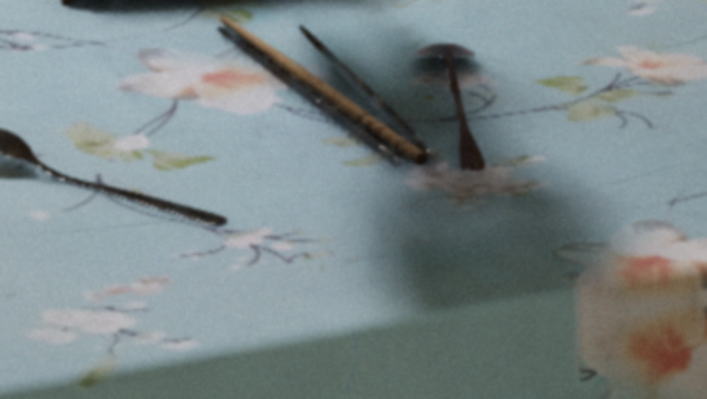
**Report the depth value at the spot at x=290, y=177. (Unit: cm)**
307

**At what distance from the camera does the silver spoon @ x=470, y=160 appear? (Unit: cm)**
308

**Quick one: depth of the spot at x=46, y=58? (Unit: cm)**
322

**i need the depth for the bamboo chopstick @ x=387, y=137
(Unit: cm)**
311

